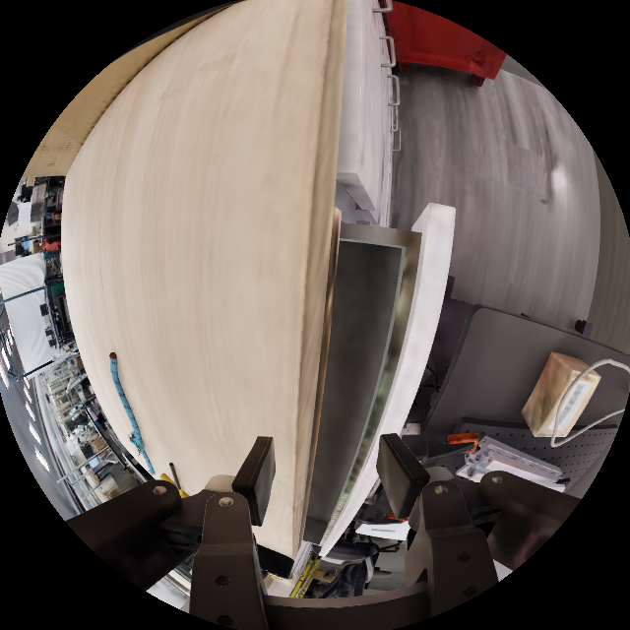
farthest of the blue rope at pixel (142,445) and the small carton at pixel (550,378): blue rope
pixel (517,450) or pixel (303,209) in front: pixel (303,209)
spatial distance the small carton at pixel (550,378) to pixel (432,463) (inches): 8.0
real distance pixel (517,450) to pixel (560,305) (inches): 39.3
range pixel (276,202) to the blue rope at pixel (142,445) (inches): 20.6
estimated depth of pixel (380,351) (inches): 10.2
